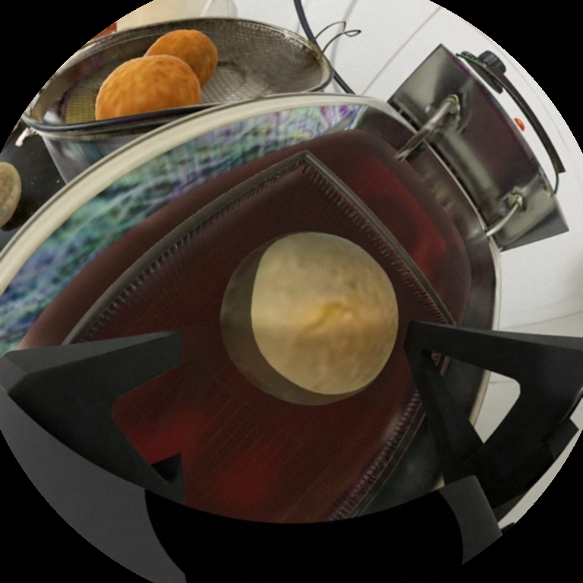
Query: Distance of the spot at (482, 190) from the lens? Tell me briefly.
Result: 0.125 metres from the camera.
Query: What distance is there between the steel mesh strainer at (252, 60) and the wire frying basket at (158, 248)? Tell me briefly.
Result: It comes to 0.257 metres.
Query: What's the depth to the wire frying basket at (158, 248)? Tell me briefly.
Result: It's about 0.054 metres away.
